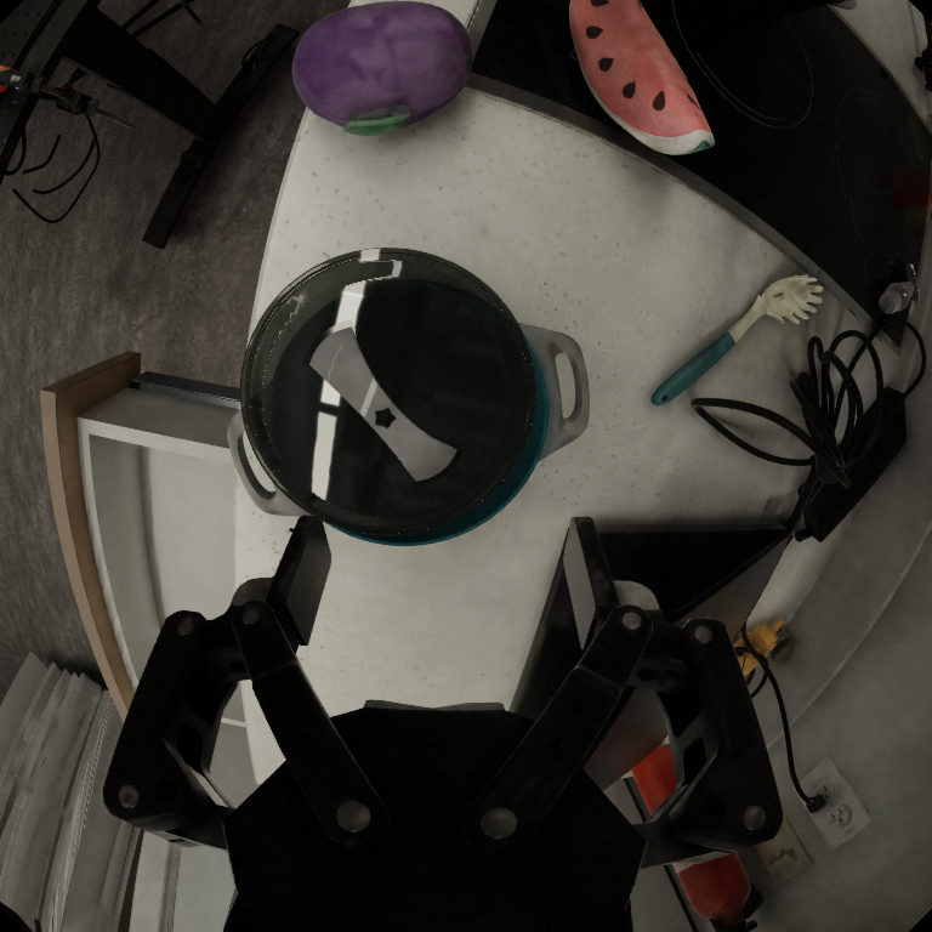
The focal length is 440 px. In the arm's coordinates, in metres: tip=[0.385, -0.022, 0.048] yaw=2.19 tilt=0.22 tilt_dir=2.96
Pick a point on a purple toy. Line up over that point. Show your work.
Purple toy: pixel (384, 89)
Going straight down, the gripper lands at: (438, 488)
Offset right in the picture ~ -0.017 m
Offset up in the picture ~ 0.163 m
Picture right, in the arm's axes = (cos(yaw), sin(yaw)) = (cos(2.19), sin(2.19)) = (-0.580, 0.814)
Picture up, in the arm's axes = (-sin(yaw), cos(yaw)) = (-0.814, -0.580)
Move = offset right * picture right + offset up * picture up = -0.017 * (-0.580, 0.814) + 0.163 * (-0.814, -0.580) = (-0.123, -0.108) m
New position = tip + move = (0.385, -0.022) + (-0.123, -0.108) = (0.262, -0.130) m
Length of the move = sqrt((-0.123)**2 + (-0.108)**2) = 0.164 m
Lined up already (within 0.02 m)? 0.164 >= 0.02, so no
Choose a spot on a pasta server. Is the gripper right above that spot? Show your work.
Pasta server: pixel (800, 290)
Going straight down, the gripper lands at: (438, 488)
Offset right in the picture ~ 0.280 m
Offset up in the picture ~ 0.093 m
Picture right, in the arm's axes = (cos(yaw), sin(yaw)) = (cos(2.19), sin(2.19)) = (-0.580, 0.814)
Picture up, in the arm's axes = (-sin(yaw), cos(yaw)) = (-0.814, -0.580)
Move = offset right * picture right + offset up * picture up = 0.280 * (-0.580, 0.814) + 0.093 * (-0.814, -0.580) = (-0.238, 0.174) m
New position = tip + move = (0.385, -0.022) + (-0.238, 0.174) = (0.147, 0.152) m
Length of the move = sqrt((-0.238)**2 + 0.174**2) = 0.295 m
Lined up (within 0.02 m)? 0.295 >= 0.02, so no
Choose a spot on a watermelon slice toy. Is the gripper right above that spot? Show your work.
Watermelon slice toy: pixel (620, 68)
Going straight down, the gripper lands at: (438, 488)
Offset right in the picture ~ 0.097 m
Offset up in the picture ~ 0.195 m
Picture right, in the arm's axes = (cos(yaw), sin(yaw)) = (cos(2.19), sin(2.19)) = (-0.580, 0.814)
Picture up, in the arm's axes = (-sin(yaw), cos(yaw)) = (-0.814, -0.580)
Move = offset right * picture right + offset up * picture up = 0.097 * (-0.580, 0.814) + 0.195 * (-0.814, -0.580) = (-0.215, -0.034) m
New position = tip + move = (0.385, -0.022) + (-0.215, -0.034) = (0.170, -0.056) m
Length of the move = sqrt((-0.215)**2 + (-0.034)**2) = 0.218 m
Lined up (within 0.02 m)? 0.218 >= 0.02, so no
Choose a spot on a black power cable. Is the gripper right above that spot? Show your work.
Black power cable: pixel (765, 414)
Going straight down, the gripper lands at: (438, 488)
Offset right in the picture ~ 0.185 m
Offset up in the picture ~ 0.017 m
Picture right, in the arm's axes = (cos(yaw), sin(yaw)) = (cos(2.19), sin(2.19)) = (-0.580, 0.814)
Picture up, in the arm's axes = (-sin(yaw), cos(yaw)) = (-0.814, -0.580)
Move = offset right * picture right + offset up * picture up = 0.185 * (-0.580, 0.814) + 0.017 * (-0.814, -0.580) = (-0.121, 0.141) m
New position = tip + move = (0.385, -0.022) + (-0.121, 0.141) = (0.264, 0.119) m
Length of the move = sqrt((-0.121)**2 + 0.141**2) = 0.186 m
Lined up (within 0.02 m)? 0.186 >= 0.02, so no
